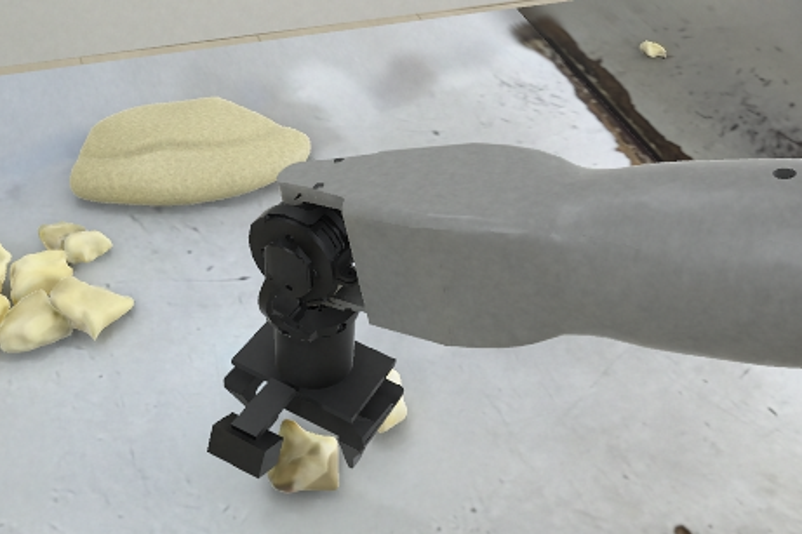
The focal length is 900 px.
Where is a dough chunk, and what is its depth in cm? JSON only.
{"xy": [73, 300], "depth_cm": 83.4}
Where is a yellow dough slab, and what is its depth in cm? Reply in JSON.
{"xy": [141, 169], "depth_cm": 97.6}
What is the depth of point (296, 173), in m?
0.548
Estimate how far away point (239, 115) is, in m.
1.056
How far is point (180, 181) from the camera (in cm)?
97.7
